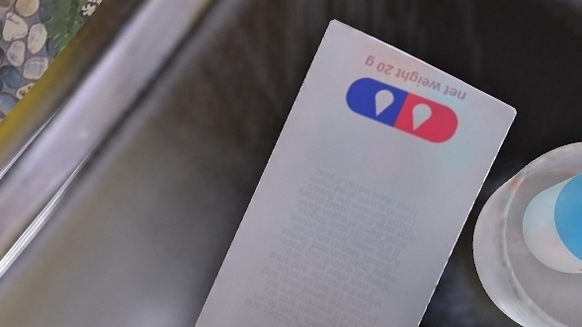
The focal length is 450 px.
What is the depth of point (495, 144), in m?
0.099
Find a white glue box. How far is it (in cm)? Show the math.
Pixel: (317, 278)
Endpoints: (239, 228), (424, 312)
Apparent span = sqrt((424 - 239)^2 + (312 - 228)^2) = 203 px
Real span: about 4.4 cm
Depth = focal length * real span / apparent span = 450 * 4.4 / 203 = 9.8 cm
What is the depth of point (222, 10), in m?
0.137
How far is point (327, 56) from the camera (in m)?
0.107
